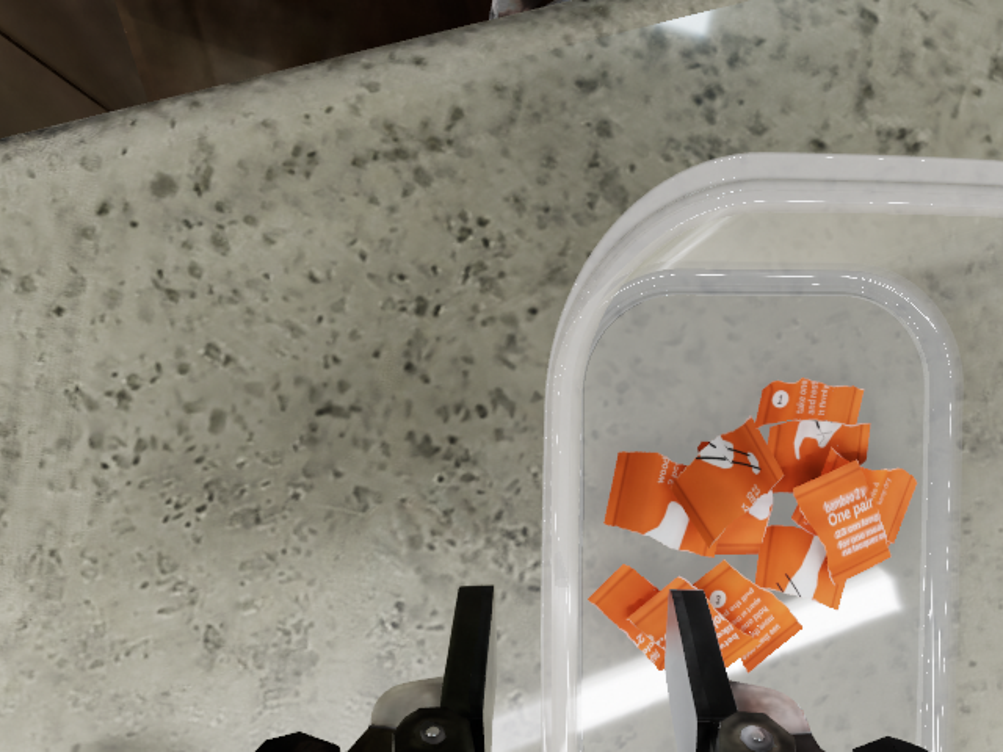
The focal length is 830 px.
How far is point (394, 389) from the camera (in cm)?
20.2
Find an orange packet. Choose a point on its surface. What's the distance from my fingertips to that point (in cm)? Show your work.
Where the fingertips would meet: at (578, 622), depth ~ 17.3 cm
Orange packet: at (843, 494), depth ~ 20.5 cm
Forward = object depth - fingertip depth = 20.5 - 17.3 = 3.2 cm
Right of the fingertips ~ 6.6 cm
Down from the fingertips ~ -2.2 cm
Distance = sqrt(forward**2 + right**2 + down**2) = sqrt(3.2**2 + 6.6**2 + (-2.2)**2) = 7.7 cm
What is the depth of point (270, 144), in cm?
19.4
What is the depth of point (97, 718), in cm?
19.5
